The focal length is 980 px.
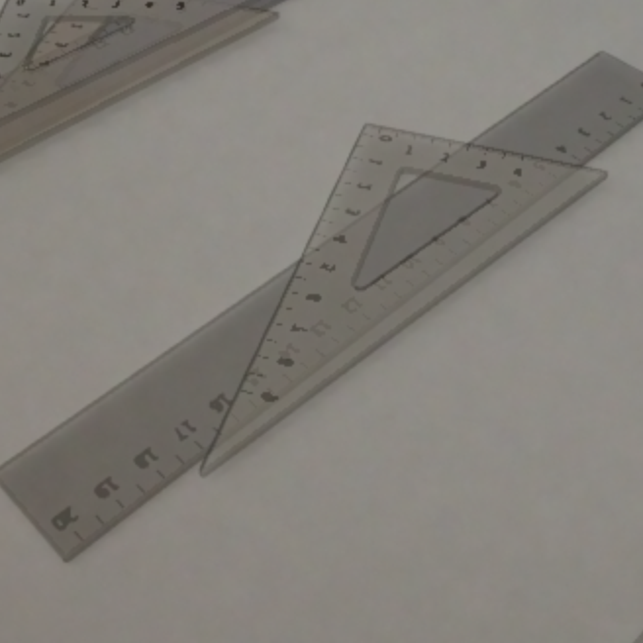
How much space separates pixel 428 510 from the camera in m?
0.200

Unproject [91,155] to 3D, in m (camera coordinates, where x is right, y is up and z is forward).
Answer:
(-0.063, 0.045, 0.273)

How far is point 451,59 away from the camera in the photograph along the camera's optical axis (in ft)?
0.972

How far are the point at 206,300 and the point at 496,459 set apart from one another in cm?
8.0

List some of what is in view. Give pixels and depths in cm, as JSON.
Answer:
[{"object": "clear ruler", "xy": [65, 500], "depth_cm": 20.2}, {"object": "small set square", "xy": [148, 14], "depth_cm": 30.5}]

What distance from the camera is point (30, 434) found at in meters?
0.216

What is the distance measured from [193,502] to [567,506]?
0.077 meters

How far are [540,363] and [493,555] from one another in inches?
1.96

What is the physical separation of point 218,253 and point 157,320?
0.025 metres

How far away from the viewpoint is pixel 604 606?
185 mm

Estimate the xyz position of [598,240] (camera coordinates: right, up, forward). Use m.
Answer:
(0.071, 0.021, 0.246)

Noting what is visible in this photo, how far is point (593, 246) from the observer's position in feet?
0.804

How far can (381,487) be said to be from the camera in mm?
204

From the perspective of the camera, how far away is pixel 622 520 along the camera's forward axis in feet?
0.645

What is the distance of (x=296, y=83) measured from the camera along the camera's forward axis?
0.955 ft
